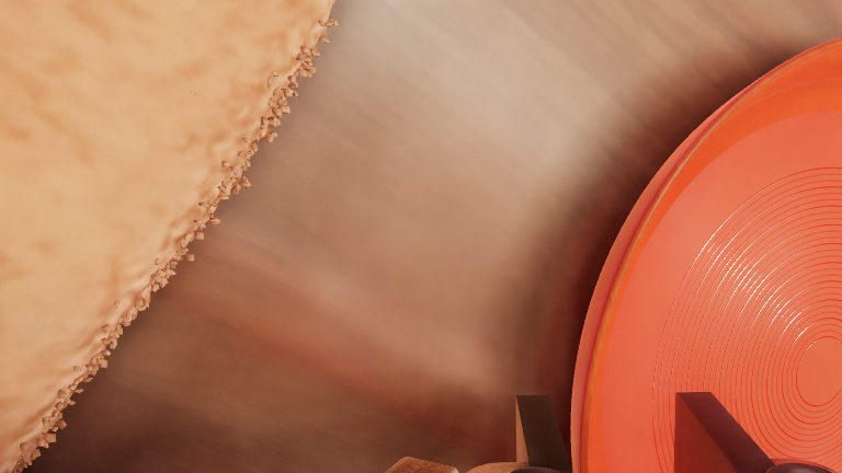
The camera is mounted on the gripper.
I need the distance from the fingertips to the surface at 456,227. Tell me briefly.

56 mm.

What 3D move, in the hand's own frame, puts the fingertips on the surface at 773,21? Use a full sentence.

Move 48 mm to the right, 90 mm up and 54 mm forward.

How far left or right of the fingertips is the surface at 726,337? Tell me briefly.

Roughly 37 mm to the right.

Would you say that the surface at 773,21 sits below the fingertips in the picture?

No.

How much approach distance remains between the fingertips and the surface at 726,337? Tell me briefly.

Roughly 41 mm.

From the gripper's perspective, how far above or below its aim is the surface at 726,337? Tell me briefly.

You need 9 mm up.

